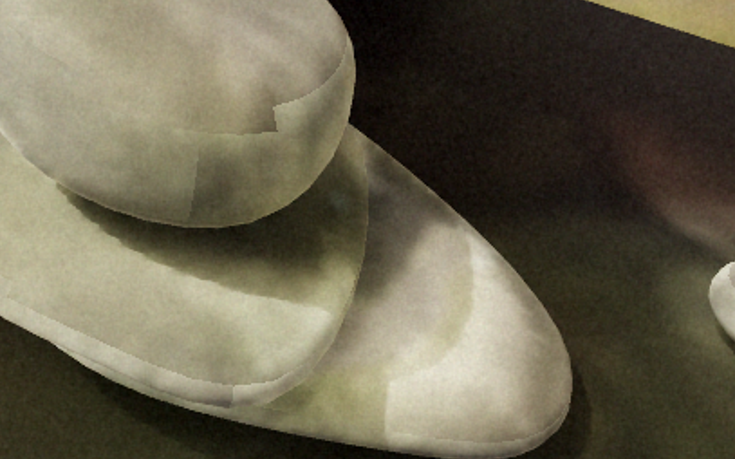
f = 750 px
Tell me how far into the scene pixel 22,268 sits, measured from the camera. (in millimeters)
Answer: 69 mm
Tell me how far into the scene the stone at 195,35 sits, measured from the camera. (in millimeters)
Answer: 66 mm
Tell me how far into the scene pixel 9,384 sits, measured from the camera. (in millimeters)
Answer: 85 mm
